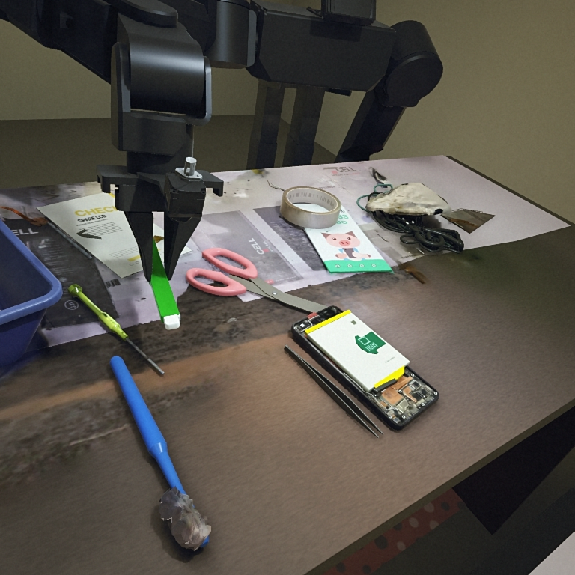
Q: Report the depth value at the pink scissors located at (244,284). Give it in millimetres.
A: 576 mm
Q: Report the depth value at point (472,205). Give it in millimetres.
A: 907 mm
Q: Report the depth value at the blue brush located at (183,522). Give it in millimetres.
A: 323 mm
Q: Report the depth value at point (407,366). Give it in millimetres.
A: 502 mm
